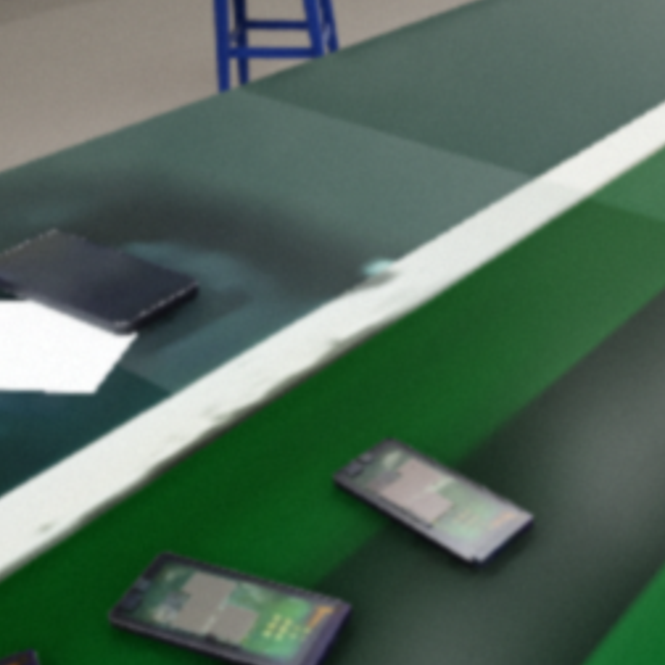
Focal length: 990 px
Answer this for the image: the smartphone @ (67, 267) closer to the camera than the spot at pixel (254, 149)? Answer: Yep.
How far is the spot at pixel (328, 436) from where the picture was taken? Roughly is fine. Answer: Roughly 63 cm.
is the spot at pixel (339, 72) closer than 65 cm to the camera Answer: Nope.
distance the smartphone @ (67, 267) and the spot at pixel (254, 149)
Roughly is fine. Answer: Roughly 29 cm.
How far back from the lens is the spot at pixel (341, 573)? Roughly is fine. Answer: Roughly 53 cm.
